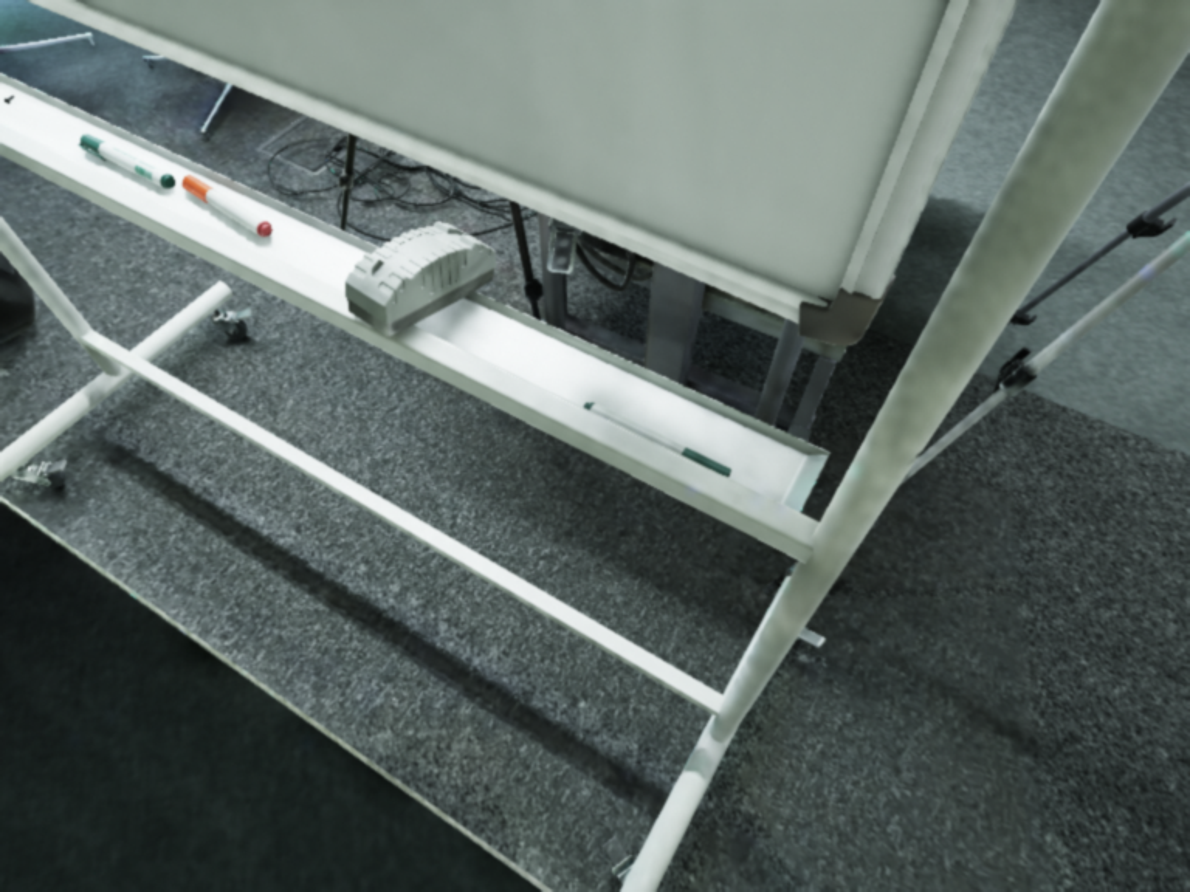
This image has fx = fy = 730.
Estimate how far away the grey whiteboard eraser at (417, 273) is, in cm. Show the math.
Real size ≈ 13.4 cm
Endpoints: (348, 311), (478, 241)
Size in pixels = sqrt((478 - 348)^2 + (311 - 241)^2) = 148 px
Distance = focal length * real size / size in pixels = 730 * 13.4 / 148 = 66.1 cm
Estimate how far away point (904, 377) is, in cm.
38.3
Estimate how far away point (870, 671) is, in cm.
117.7
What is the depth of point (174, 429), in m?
1.435
